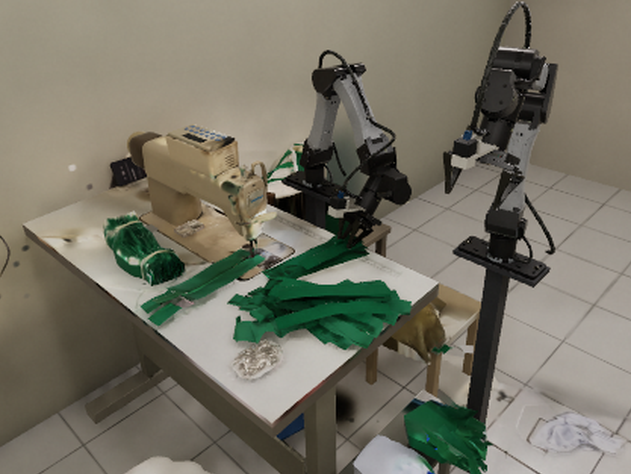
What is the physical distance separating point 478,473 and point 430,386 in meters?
0.520

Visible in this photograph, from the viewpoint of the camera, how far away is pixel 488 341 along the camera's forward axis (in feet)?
4.903

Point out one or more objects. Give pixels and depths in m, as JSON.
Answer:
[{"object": "green strips", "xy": [454, 427], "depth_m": 1.467}, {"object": "green fabric strip", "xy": [369, 308], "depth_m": 1.225}, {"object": "white plastic bag", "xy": [386, 468], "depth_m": 1.274}, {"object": "cream sewing machine", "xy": [186, 153], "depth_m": 1.398}]

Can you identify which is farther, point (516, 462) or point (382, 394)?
point (382, 394)

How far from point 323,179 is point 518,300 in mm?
1209

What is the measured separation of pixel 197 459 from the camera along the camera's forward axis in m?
1.827

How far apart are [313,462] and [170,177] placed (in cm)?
81.3

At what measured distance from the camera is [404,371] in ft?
6.980

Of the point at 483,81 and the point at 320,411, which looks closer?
the point at 483,81

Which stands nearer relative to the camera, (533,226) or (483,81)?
(483,81)

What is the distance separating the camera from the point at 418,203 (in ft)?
10.581

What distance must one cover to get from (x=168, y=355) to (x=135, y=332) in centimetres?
23.7

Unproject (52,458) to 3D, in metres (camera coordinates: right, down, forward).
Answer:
(-0.846, 0.708, 1.844)

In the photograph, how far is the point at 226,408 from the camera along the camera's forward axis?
5.402 ft

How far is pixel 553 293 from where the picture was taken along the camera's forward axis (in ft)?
8.209

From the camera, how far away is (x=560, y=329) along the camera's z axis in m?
2.303

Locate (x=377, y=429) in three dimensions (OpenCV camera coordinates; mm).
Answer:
(204, 633, 1911)

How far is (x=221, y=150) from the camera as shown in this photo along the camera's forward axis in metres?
1.346
